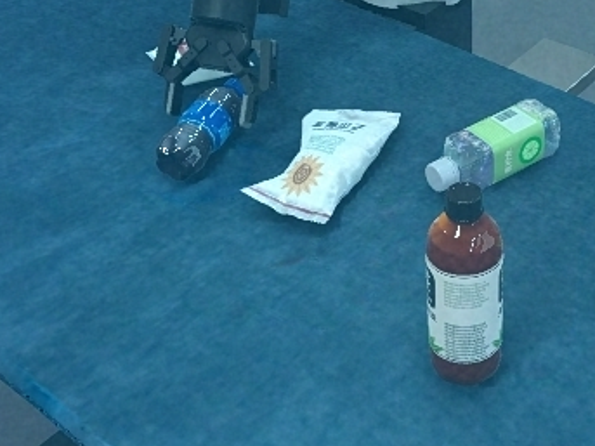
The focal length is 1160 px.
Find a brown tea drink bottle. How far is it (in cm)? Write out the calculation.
Location: (479, 249)
Edge pixels: (427, 299), (503, 299)
Apparent span = 503 - 427 = 76 px
Actual span ~ 6.6 cm
Distance from the camera = focal length * actual span / apparent span = 1160 * 6.6 / 76 = 100.7 cm
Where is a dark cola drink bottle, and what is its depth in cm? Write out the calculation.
Location: (224, 106)
Edge pixels: (180, 116), (218, 148)
Apparent span = sqrt((218 - 180)**2 + (148 - 116)**2) = 50 px
Actual span ~ 5.5 cm
Distance from the camera = focal length * actual span / apparent span = 1160 * 5.5 / 50 = 127.6 cm
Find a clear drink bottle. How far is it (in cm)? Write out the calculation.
Location: (502, 143)
Edge pixels: (491, 116), (518, 171)
Apparent span = sqrt((518 - 491)**2 + (171 - 116)**2) = 61 px
Actual span ~ 6.9 cm
Distance from the camera = focal length * actual span / apparent span = 1160 * 6.9 / 61 = 131.2 cm
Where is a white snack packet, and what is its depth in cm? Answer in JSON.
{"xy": [306, 179], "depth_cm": 125.4}
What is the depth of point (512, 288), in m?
1.164
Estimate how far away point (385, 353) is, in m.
1.095
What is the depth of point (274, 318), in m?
1.133
